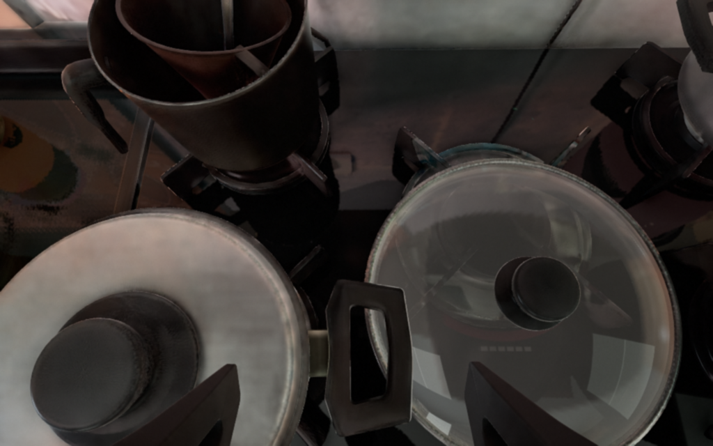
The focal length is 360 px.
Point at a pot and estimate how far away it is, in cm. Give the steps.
Location: (378, 408)
Edge pixels: (347, 279), (372, 430)
Size in pixels = sqrt((372 - 347)^2 + (430 - 279)^2) = 153 px
True size ≈ 7.9 cm
Distance from the camera = focal length * true size / size in pixels = 360 * 7.9 / 153 = 18.6 cm
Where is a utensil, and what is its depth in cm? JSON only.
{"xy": [229, 45], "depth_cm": 30.0}
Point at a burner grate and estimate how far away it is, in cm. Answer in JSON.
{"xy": [657, 58], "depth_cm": 38.1}
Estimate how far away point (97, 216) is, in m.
0.410
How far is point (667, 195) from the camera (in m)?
0.379
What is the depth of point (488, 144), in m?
0.383
